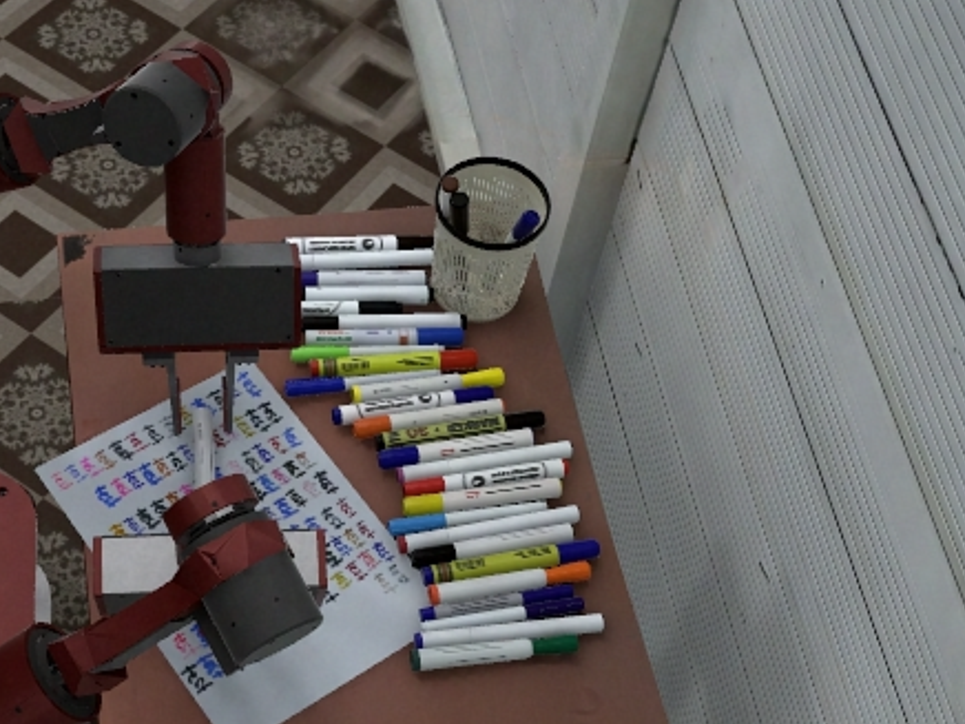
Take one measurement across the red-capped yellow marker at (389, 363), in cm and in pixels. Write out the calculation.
Physical span ≈ 14.7 cm
Edges: (310, 368), (477, 358)
Apparent span = √((477 − 310)² + (368 − 358)²) = 167 px
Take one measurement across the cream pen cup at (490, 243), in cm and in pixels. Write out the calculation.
Physical span ≈ 14.5 cm
Edges: (488, 320), (494, 157)
Apparent span = √((494 − 488)² + (320 − 157)²) = 163 px
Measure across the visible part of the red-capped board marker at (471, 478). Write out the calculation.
Physical span ≈ 14.3 cm
Edges: (403, 488), (568, 466)
Apparent span = √((568 − 403)² + (488 − 466)²) = 166 px
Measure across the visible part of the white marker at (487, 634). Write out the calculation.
Physical span ≈ 15.5 cm
Edges: (414, 642), (603, 622)
Apparent span = √((603 − 414)² + (642 − 622)²) = 190 px
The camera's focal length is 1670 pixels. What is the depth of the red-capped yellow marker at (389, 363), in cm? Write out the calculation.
Depth = focal length × physical span ÷ apparent span = 1670 × 14.7 ÷ 167 = 147.0 cm
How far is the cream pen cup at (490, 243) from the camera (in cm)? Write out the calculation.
Depth = focal length × physical span ÷ apparent span = 1670 × 14.5 ÷ 163 = 148.6 cm
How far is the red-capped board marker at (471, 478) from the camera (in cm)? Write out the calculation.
Depth = focal length × physical span ÷ apparent span = 1670 × 14.3 ÷ 166 = 143.9 cm
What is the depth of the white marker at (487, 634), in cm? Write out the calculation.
Depth = focal length × physical span ÷ apparent span = 1670 × 15.5 ÷ 190 = 136.2 cm
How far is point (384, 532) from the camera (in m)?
1.379
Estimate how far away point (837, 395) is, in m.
1.419
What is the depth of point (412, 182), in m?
2.602
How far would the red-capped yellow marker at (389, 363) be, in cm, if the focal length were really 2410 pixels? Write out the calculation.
Depth = focal length × physical span ÷ apparent span = 2410 × 14.7 ÷ 167 = 212.1 cm
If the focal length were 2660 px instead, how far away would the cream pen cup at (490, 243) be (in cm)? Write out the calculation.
Depth = focal length × physical span ÷ apparent span = 2660 × 14.5 ÷ 163 = 236.6 cm
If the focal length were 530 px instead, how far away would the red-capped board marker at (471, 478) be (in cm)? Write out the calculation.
Depth = focal length × physical span ÷ apparent span = 530 × 14.3 ÷ 166 = 45.7 cm
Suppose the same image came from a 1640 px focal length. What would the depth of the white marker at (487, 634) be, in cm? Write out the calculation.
Depth = focal length × physical span ÷ apparent span = 1640 × 15.5 ÷ 190 = 133.8 cm
